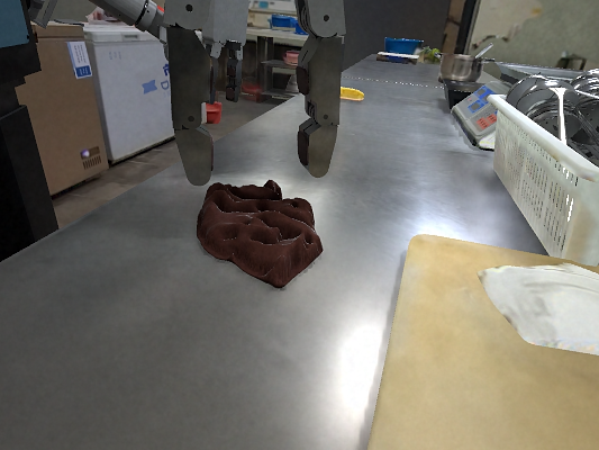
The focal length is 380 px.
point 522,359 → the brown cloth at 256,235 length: 0.231 meters.
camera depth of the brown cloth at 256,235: 0.360 meters.
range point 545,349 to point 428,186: 0.346 meters.
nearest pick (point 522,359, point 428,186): Point 522,359.
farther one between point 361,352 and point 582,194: Point 582,194.
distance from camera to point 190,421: 0.218 meters.
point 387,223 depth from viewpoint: 0.449 meters.
